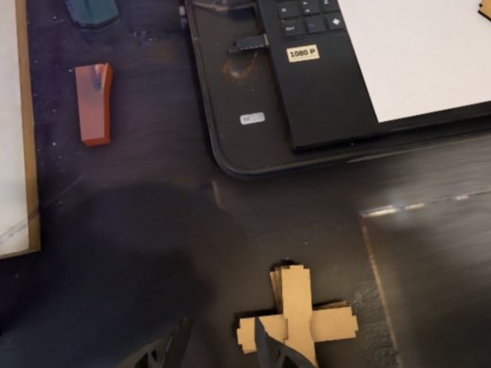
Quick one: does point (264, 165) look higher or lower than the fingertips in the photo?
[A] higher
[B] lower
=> [A] higher
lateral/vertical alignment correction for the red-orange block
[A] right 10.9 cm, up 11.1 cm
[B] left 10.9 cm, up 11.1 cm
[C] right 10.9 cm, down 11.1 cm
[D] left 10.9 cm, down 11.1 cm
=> [B] left 10.9 cm, up 11.1 cm
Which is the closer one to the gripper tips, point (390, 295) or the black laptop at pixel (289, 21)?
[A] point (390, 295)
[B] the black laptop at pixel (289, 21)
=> [A] point (390, 295)
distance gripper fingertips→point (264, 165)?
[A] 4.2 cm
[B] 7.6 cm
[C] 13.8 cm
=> [C] 13.8 cm
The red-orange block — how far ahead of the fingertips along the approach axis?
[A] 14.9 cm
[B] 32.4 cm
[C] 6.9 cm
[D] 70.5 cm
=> [A] 14.9 cm
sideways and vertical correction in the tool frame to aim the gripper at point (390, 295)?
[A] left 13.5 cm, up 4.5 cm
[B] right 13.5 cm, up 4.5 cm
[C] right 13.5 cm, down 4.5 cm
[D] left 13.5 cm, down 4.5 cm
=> [C] right 13.5 cm, down 4.5 cm
